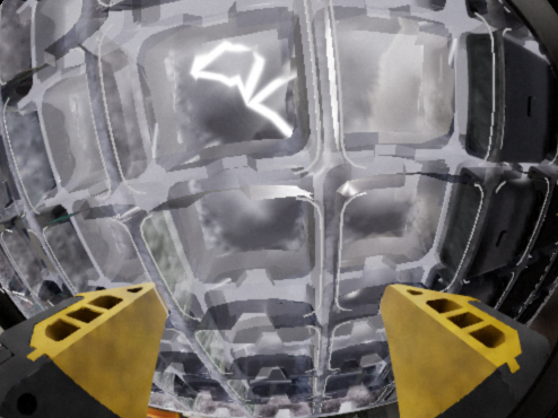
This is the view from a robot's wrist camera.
- Give me the range from the camera to the dark square block at (525, 120). (Unit: centimeters)
- ~4.9cm.
- What is the Euclidean distance between the dark square block at (525, 120) and pixel (136, 393)? (Unit: centimeters)
- ~17.5cm.
- depth of pixel (438, 354)
(Unit: centimeters)
- ~4.9cm.
- Work out how far the black square block at (515, 220) is from the camera's viewpoint. (Unit: centimeters)
- ~6.9cm.
- Pixel (495, 241) — depth? (Unit: centimeters)
- ~7.3cm.
- What's the camera's distance to pixel (482, 260)? (Unit: centimeters)
- ~7.8cm.
